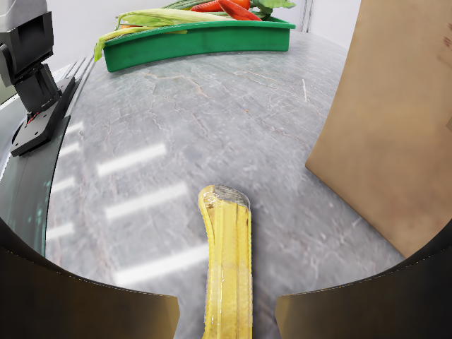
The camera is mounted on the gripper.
> For the green plastic basket at (x=171, y=44), give the up-or-down offset from the gripper's boresight in the wrist image. No need to be exact.
up by 10 inches
> Which is closer to the hand's fingertips, the yellow utility knife at (x=226, y=233) or point (x=95, y=194)?
the yellow utility knife at (x=226, y=233)
> Where is point (x=357, y=173) relative to my fingertips, in my own frame? No need to be exact.
right by 3 inches, up by 2 inches and forward by 2 inches
> For the next grasp on the green plastic basket at (x=171, y=44), shift left or shift right?
left
> What about point (x=333, y=279), within 3.6 inches of the jaw tips?
yes
> Ignoring left-right and up-down, how far ahead of the fingers along the tool axis is the green plastic basket at (x=171, y=44)? No need to be exact.
roughly 9 inches
